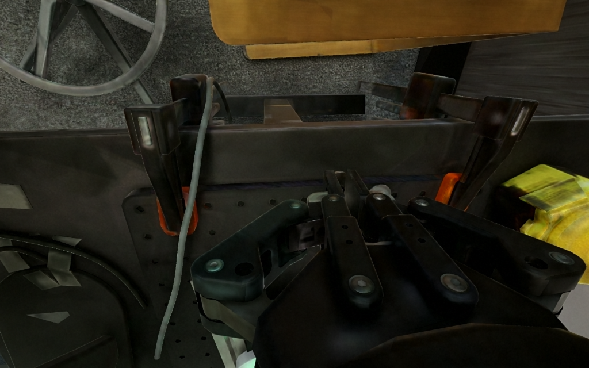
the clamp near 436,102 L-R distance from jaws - 10.5 centimetres to the right.
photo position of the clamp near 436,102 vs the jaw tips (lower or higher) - Higher.
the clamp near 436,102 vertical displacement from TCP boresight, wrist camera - 3.8 centimetres up.
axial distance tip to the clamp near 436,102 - 9.6 centimetres.
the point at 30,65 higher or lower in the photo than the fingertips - Higher.
